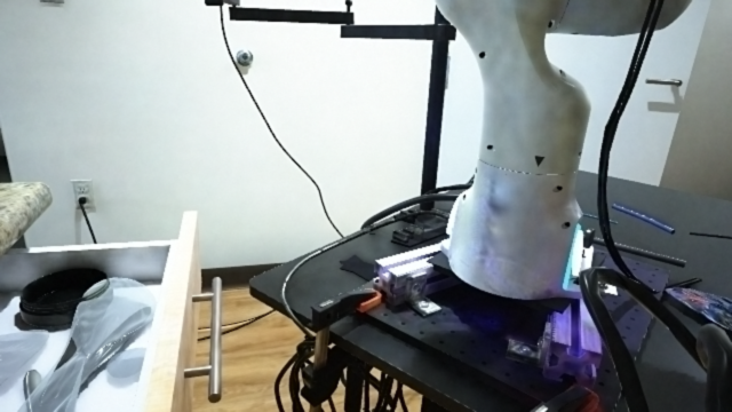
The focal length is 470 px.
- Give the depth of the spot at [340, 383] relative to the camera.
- 151 cm.
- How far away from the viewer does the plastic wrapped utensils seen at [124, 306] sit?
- 55 cm.
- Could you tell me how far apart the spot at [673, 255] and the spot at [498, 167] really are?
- 49 cm.
